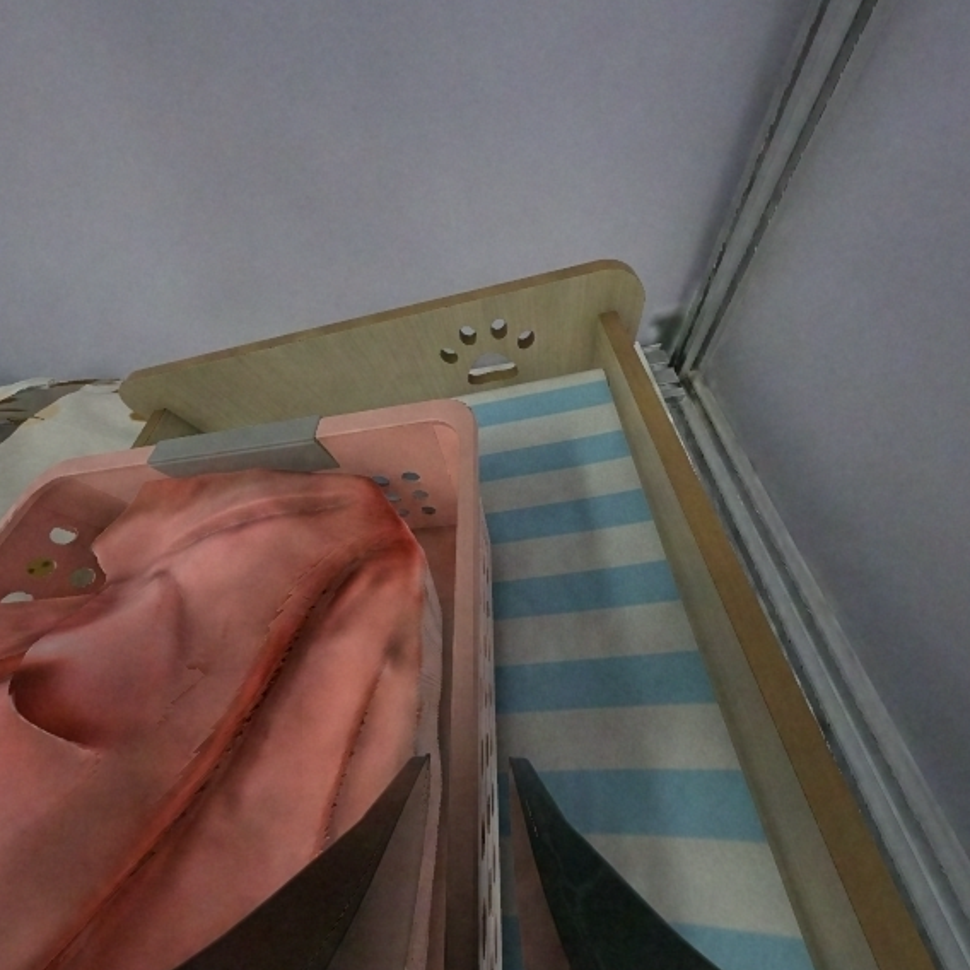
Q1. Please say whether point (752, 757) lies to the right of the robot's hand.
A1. yep

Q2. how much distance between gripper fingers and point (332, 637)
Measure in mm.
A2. 56 millimeters from the fingertips.

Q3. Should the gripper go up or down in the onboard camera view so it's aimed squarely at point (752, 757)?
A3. The answer is down.

